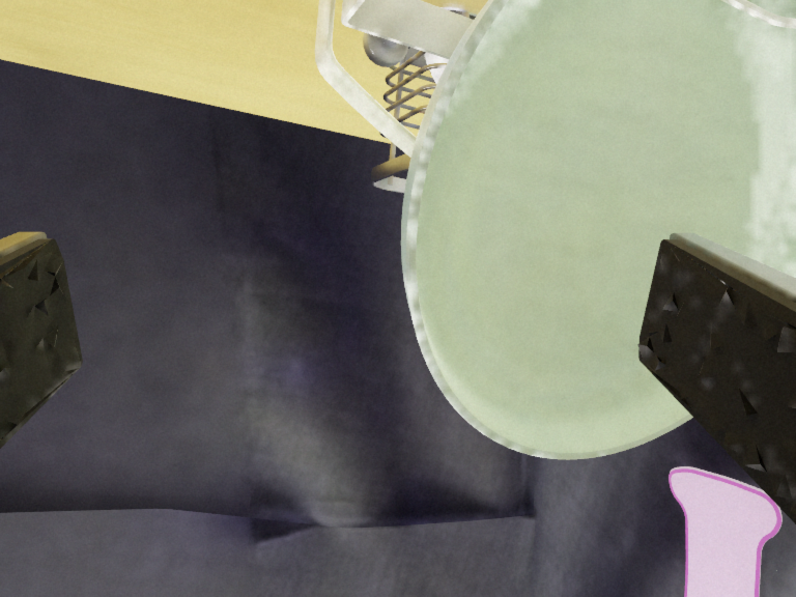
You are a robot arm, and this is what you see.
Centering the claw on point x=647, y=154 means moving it 11 centimetres to the right and 1 centimetre up.
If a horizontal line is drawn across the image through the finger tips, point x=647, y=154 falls above it.
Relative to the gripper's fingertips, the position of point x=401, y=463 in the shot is lower.
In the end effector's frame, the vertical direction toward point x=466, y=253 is down.
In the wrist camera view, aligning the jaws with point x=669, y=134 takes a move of 12 centimetres to the right and 1 centimetre up.
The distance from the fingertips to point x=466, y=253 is 12 centimetres.
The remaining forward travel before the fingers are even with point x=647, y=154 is 14 centimetres.
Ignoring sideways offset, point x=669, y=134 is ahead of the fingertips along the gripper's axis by 14 centimetres.
